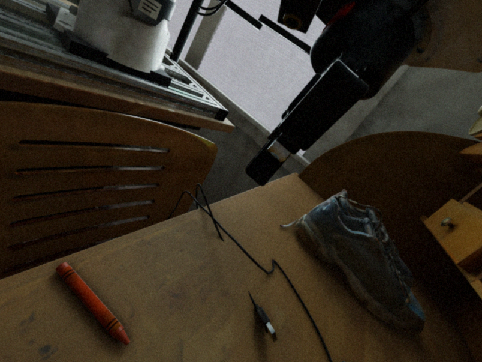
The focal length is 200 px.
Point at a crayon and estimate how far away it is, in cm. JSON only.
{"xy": [78, 285], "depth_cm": 16.2}
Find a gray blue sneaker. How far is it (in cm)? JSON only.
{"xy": [401, 309], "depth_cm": 33.6}
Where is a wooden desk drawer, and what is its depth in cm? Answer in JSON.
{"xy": [463, 238], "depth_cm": 34.0}
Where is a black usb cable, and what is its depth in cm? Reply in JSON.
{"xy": [260, 266], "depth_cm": 26.1}
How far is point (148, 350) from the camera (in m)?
0.160
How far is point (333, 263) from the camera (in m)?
0.372
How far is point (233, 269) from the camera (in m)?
0.266
